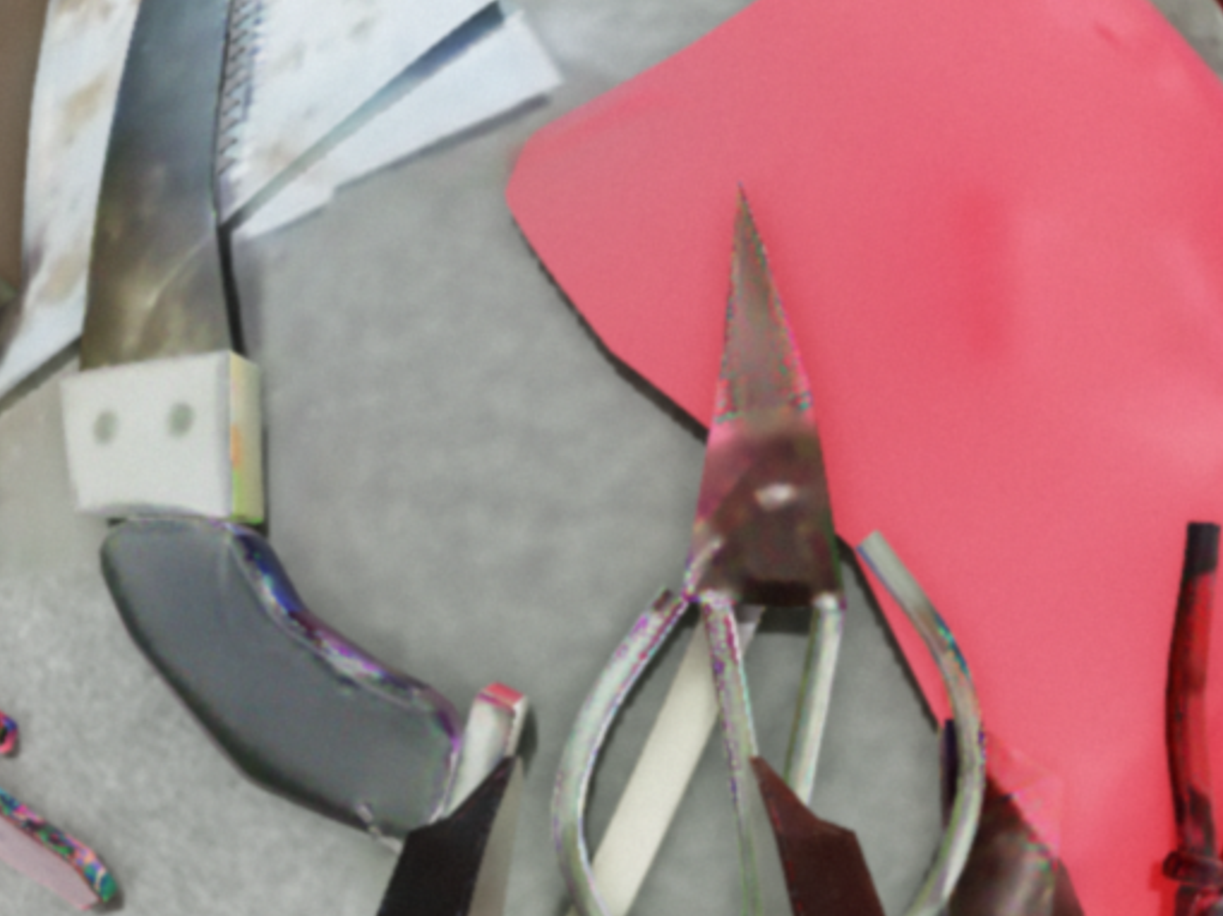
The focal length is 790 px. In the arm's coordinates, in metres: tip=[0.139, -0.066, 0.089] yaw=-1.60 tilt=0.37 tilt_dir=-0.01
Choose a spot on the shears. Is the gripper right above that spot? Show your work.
Shears: pixel (766, 499)
Spot straight below the gripper: (637, 709)
Error right in the image ≈ 0.034 m
Error up in the image ≈ 0.056 m
Image right, in the arm's axes = (cos(yaw), sin(yaw)) = (cos(-1.60), sin(-1.60)) = (-0.029, -1.000)
Image up, in the arm's axes = (-sin(yaw), cos(yaw)) = (1.000, -0.029)
Move = error right · image right + error up · image up = 0.034 · (-0.029, -1.000) + 0.056 · (1.000, -0.029) = (0.055, -0.036) m
Goal = tip + move = (0.139, -0.066) + (0.055, -0.036) = (0.194, -0.102) m
Length of the move = √(0.055² + (-0.036)²) = 0.066 m
Lined up (within 0.02 m)? 0.066 ≥ 0.02, so no
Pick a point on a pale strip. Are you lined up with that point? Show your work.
Pale strip: pixel (641, 828)
Spot straight below the gripper: (637, 709)
Error right in the image ≈ 0.001 m
Error up in the image ≈ -0.033 m
Image right, in the arm's axes = (cos(yaw), sin(yaw)) = (cos(-1.60), sin(-1.60)) = (-0.029, -1.000)
Image up, in the arm's axes = (-sin(yaw), cos(yaw)) = (1.000, -0.029)
Move = error right · image right + error up · image up = 0.001 · (-0.029, -1.000) + (-0.033) · (1.000, -0.029) = (-0.033, 0.000) m
Goal = tip + move = (0.139, -0.066) + (-0.033, 0.000) = (0.106, -0.066) m
Length of the move = √((-0.033)² + 0.000²) = 0.033 m
Lined up (within 0.02 m)? 0.033 ≥ 0.02, so no
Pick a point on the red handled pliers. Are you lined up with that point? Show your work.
Red handled pliers: pixel (15, 845)
Spot straight below the gripper: (637, 709)
Error right in the image ≈ -0.214 m
Error up in the image ≈ -0.064 m
Image right, in the arm's axes = (cos(yaw), sin(yaw)) = (cos(-1.60), sin(-1.60)) = (-0.029, -1.000)
Image up, in the arm's axes = (-sin(yaw), cos(yaw)) = (1.000, -0.029)
Move = error right · image right + error up · image up = -0.214 · (-0.029, -1.000) + (-0.064) · (1.000, -0.029) = (-0.058, 0.216) m
Goal = tip + move = (0.139, -0.066) + (-0.058, 0.216) = (0.081, 0.150) m
Length of the move = √((-0.058)² + 0.216²) = 0.224 m
Lined up (within 0.02 m)? 0.224 ≥ 0.02, so no
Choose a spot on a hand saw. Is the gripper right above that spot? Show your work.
Hand saw: pixel (238, 675)
Spot straight below the gripper: (637, 709)
Error right in the image ≈ -0.108 m
Error up in the image ≈ 0.008 m
Image right, in the arm's axes = (cos(yaw), sin(yaw)) = (cos(-1.60), sin(-1.60)) = (-0.029, -1.000)
Image up, in the arm's axes = (-sin(yaw), cos(yaw)) = (1.000, -0.029)
Move = error right · image right + error up · image up = -0.108 · (-0.029, -1.000) + 0.008 · (1.000, -0.029) = (0.011, 0.108) m
Goal = tip + move = (0.139, -0.066) + (0.011, 0.108) = (0.150, 0.042) m
Length of the move = √(0.011² + 0.108²) = 0.109 m
Lined up (within 0.02 m)? 0.109 ≥ 0.02, so no
